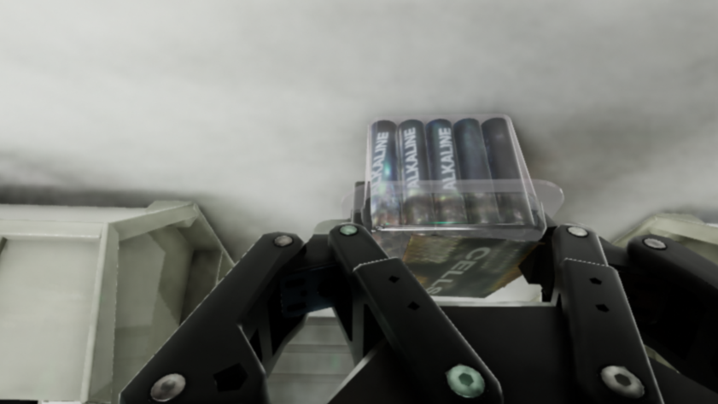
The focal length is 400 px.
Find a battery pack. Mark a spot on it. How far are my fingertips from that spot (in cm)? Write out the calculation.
Where the fingertips would meet: pixel (434, 200), depth ≈ 16.4 cm
Battery pack: pixel (469, 246), depth ≈ 12.6 cm
Forward = object depth - fingertip depth = 12.6 - 16.4 = -3.8 cm
Right of the fingertips ≈ 0.4 cm
Down from the fingertips ≈ 1.1 cm
Distance = √(forward² + right² + down²) = √((-3.8)² + 0.4² + 1.1²) = 4.0 cm
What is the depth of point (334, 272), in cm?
11.1
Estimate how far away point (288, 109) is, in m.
0.144
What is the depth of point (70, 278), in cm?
13.7
